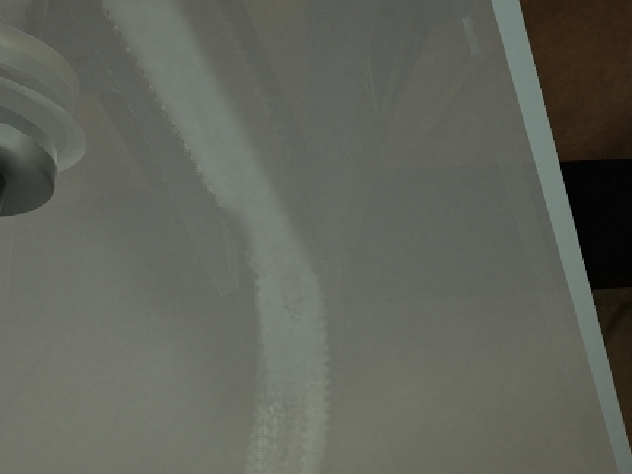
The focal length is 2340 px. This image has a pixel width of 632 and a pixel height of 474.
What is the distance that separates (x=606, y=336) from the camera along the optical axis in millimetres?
1517

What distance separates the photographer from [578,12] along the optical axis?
1.62 metres

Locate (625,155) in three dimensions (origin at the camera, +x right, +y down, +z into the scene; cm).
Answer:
(20.7, -5.5, 156.5)

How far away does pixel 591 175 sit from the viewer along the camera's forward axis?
144.2 cm

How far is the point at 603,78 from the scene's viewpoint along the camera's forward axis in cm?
159.2

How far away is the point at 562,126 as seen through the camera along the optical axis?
1.58m

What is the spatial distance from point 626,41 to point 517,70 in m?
1.35

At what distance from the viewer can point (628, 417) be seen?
1.49m

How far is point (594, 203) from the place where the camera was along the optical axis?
4.706ft

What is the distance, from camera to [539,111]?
0.28 m

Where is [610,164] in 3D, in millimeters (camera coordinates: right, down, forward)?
(182, -45, 1444)

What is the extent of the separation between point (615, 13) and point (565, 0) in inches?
1.44

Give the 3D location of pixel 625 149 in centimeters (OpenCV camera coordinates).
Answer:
(20.7, -5.9, 156.7)

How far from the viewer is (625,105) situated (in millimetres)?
1580
